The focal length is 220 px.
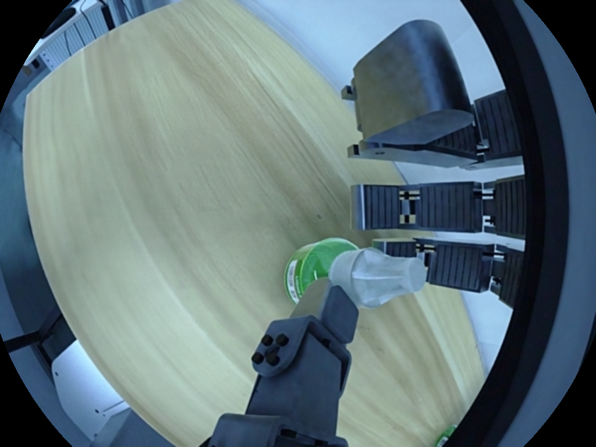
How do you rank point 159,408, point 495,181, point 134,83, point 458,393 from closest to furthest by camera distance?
point 495,181 → point 159,408 → point 134,83 → point 458,393

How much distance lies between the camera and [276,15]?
15.7 centimetres

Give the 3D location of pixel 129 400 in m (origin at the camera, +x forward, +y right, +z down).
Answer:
(0.091, -0.128, 0.134)

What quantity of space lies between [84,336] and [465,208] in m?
0.254

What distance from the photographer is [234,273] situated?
131 millimetres

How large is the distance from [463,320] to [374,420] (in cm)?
14.3

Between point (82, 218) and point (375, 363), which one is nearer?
point (82, 218)

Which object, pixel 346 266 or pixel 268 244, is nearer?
pixel 346 266

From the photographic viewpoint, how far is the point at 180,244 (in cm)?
12.4

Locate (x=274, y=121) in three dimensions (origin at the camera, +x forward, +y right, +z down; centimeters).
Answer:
(15.4, -1.8, -7.7)

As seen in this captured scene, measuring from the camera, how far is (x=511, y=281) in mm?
56

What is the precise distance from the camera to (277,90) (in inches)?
6.29

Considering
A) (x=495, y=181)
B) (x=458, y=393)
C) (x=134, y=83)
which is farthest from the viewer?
(x=458, y=393)

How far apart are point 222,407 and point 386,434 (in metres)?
0.170

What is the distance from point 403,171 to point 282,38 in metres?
0.187

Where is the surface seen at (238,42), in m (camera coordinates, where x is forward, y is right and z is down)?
(0.159, -0.059, -0.180)

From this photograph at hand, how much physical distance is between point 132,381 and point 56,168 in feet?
0.597

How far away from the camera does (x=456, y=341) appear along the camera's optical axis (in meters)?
0.174

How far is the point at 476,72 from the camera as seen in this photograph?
0.076 meters

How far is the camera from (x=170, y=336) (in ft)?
0.369

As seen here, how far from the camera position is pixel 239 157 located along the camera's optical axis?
5.63 inches

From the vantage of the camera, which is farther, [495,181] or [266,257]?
[266,257]

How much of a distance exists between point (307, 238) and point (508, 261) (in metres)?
0.119
